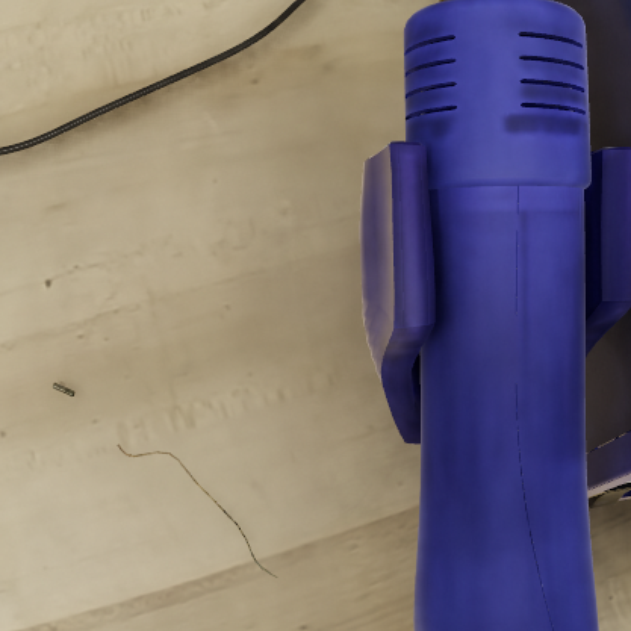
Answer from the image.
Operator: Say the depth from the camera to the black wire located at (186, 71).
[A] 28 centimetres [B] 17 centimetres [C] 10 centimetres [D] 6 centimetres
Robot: A
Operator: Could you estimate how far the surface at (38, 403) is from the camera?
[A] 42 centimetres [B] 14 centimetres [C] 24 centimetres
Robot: C
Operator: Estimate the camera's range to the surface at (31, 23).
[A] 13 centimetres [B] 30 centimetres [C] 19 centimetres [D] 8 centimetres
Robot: B
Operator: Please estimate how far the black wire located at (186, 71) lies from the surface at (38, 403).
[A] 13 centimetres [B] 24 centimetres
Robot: A
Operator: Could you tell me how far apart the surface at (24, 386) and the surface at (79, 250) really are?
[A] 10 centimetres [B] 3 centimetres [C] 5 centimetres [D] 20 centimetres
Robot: C
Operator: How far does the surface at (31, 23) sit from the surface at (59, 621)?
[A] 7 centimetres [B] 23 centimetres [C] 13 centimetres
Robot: B
